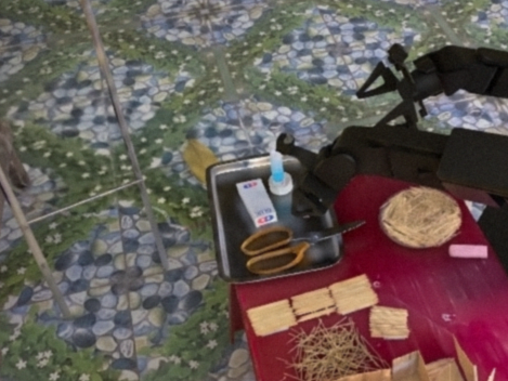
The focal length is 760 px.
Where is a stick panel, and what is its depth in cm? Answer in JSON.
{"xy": [382, 324], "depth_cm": 122.2}
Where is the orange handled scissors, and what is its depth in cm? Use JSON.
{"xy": [326, 233], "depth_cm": 134.0}
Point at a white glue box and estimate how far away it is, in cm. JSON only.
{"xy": [254, 195], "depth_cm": 140.7}
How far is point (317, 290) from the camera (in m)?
1.27
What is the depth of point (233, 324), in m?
1.73
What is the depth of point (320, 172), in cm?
125.2
